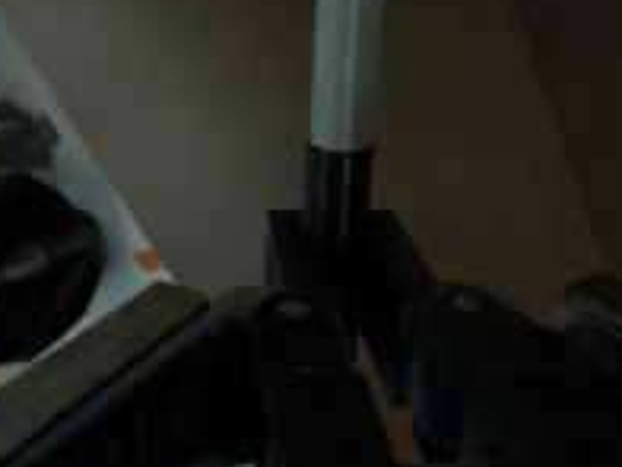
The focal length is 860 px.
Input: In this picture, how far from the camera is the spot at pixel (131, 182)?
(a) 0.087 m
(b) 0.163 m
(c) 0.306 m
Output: c
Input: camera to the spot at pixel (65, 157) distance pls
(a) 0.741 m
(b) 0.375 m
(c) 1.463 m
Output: c
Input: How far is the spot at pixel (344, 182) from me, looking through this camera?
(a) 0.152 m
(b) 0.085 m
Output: a
